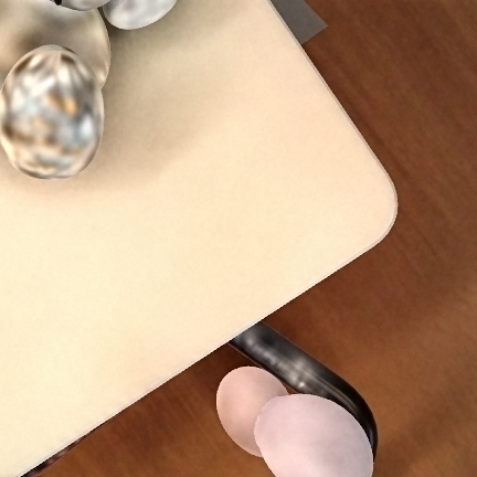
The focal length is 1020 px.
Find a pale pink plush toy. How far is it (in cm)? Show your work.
Pixel: (319, 427)
Endpoints: (216, 398), (373, 470)
Span in the image = √((373 − 216)² + (470 − 398)²) = 173 px
Actual span ≈ 2.3 cm
Depth = focal length × actual span ÷ span in the image = 1020 × 2.3 ÷ 173 = 13.6 cm
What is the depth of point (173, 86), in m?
0.176
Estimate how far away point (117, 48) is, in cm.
17.6
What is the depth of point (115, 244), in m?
0.177
